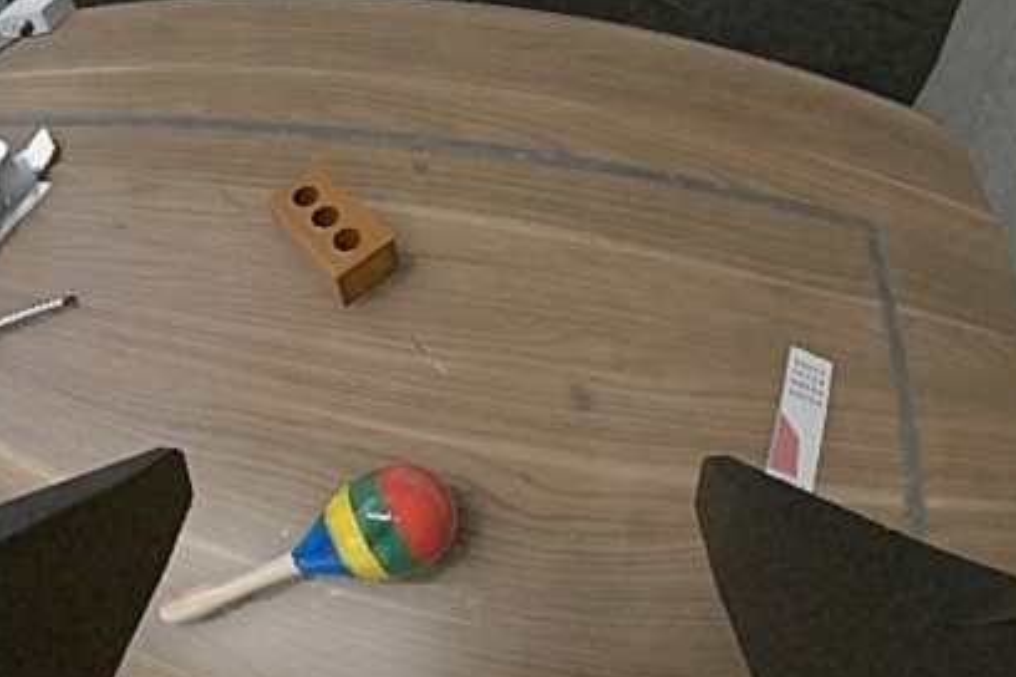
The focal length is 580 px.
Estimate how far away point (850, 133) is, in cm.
53.8
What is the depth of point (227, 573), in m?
0.298
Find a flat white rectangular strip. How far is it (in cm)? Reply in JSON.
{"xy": [795, 416], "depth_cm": 35.9}
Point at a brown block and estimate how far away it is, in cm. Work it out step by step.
Pixel: (352, 272)
Opposite edges: (304, 259), (363, 206)
Size in the image = √((363 − 304)² + (259 − 206)²) = 79 px
True size ≈ 5.6 cm
Depth = focal length × true size ÷ size in the image = 580 × 5.6 ÷ 79 = 41.1 cm
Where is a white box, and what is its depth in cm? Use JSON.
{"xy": [16, 21], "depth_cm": 61.0}
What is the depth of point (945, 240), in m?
0.464
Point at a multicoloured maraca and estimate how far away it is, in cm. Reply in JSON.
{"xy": [402, 516], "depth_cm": 26.8}
